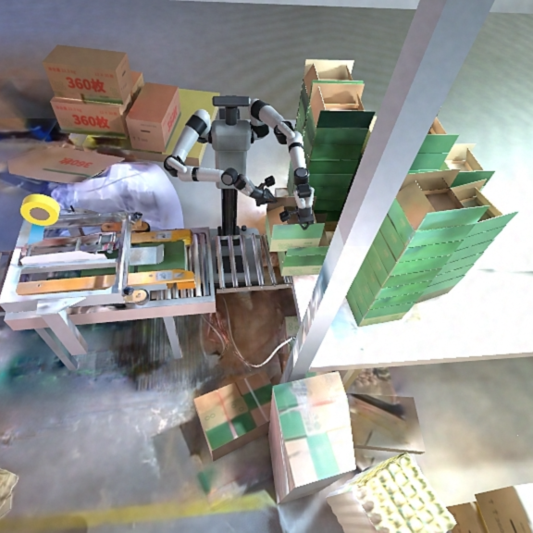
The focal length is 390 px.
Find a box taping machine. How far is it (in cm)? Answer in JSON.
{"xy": [69, 290], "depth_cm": 186.5}
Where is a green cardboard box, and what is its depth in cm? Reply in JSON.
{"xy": [370, 274], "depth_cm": 169.3}
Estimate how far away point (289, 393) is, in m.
1.691
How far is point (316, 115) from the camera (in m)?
1.698
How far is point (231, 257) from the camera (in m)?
2.144
